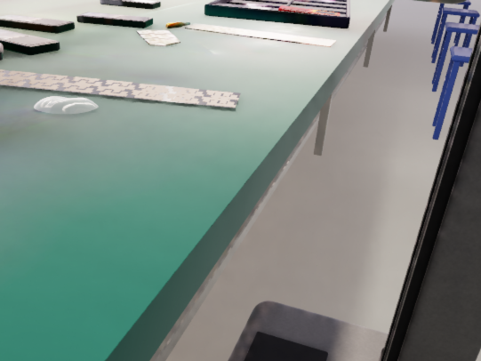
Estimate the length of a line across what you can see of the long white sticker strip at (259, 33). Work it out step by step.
Physical size ≈ 26.2 cm
Edges: (188, 25), (333, 43)
Apparent size = √((333 - 188)² + (43 - 25)²) = 146 px
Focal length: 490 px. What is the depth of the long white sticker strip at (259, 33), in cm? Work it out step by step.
Distance from the camera = focal length · physical size / apparent size = 490 · 26.2 / 146 = 87.9 cm
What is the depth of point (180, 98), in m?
0.50
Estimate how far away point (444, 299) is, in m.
0.68
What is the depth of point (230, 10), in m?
1.02
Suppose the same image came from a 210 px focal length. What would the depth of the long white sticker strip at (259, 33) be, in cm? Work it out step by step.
Distance from the camera = focal length · physical size / apparent size = 210 · 26.2 / 146 = 37.7 cm
